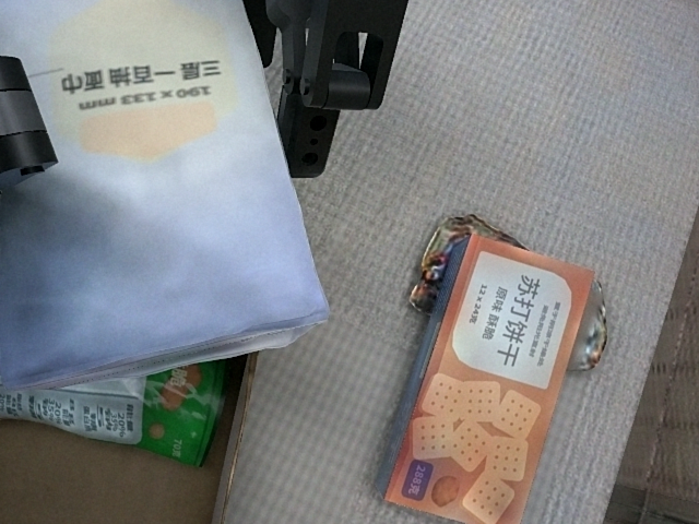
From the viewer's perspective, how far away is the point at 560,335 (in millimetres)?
361

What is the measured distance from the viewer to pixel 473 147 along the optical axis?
1.522 ft

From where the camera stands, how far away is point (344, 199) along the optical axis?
1.418 ft

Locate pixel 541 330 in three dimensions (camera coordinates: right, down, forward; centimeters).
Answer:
(14.1, 5.0, 36.0)

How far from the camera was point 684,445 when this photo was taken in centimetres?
59.6

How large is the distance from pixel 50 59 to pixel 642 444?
2.541 feet

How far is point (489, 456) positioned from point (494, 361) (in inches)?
2.57

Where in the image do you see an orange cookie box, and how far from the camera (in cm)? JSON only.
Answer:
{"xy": [476, 393], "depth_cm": 34.8}

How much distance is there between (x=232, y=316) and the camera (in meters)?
0.157

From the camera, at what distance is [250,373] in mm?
281

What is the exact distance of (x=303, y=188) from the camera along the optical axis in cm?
43.0

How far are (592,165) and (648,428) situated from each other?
1.319 feet

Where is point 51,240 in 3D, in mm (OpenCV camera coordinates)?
(-104, -7, 170)

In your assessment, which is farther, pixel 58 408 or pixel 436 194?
pixel 436 194

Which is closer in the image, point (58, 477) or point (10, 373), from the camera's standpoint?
point (10, 373)

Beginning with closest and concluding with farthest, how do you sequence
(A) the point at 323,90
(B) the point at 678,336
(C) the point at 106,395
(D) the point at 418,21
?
(A) the point at 323,90 → (C) the point at 106,395 → (D) the point at 418,21 → (B) the point at 678,336

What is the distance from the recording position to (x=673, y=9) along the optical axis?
1.797 feet

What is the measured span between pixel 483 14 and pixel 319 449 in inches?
17.92
